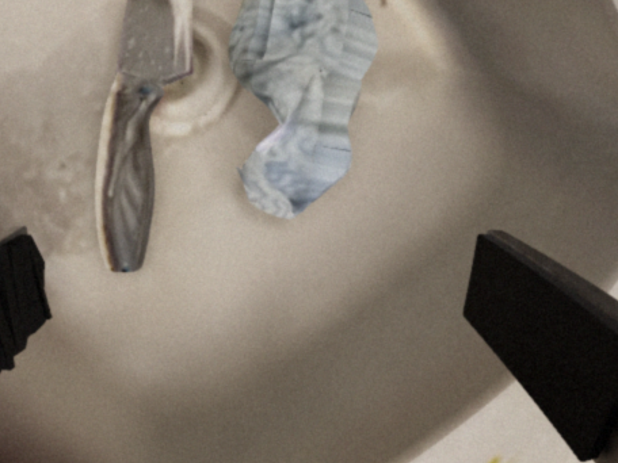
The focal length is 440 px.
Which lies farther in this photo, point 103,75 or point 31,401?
point 103,75

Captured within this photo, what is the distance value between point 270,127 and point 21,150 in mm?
175

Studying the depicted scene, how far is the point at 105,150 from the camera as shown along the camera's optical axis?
252 mm

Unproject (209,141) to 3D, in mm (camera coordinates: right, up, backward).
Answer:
(-66, 61, -283)

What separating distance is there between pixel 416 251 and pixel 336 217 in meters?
0.063

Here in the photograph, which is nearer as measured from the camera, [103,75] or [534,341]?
[534,341]

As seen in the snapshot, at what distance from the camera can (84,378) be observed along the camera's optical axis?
0.250 meters

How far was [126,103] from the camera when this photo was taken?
0.812 ft

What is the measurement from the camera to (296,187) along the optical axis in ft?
0.827

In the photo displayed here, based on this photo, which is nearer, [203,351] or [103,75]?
[103,75]

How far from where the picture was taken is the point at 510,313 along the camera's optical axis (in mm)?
72

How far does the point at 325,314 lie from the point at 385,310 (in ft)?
0.162

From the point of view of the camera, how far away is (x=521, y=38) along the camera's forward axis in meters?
0.217

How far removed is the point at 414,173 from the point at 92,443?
0.281 meters

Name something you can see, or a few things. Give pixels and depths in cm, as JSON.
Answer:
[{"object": "knife", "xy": [152, 18], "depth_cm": 24.7}, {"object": "blue cleaning cloth", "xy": [289, 11], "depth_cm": 22.0}]

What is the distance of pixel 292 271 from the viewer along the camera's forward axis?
30.9 centimetres

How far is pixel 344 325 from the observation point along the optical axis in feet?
0.965

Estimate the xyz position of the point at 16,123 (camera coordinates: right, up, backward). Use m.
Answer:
(-0.198, 0.081, -0.248)
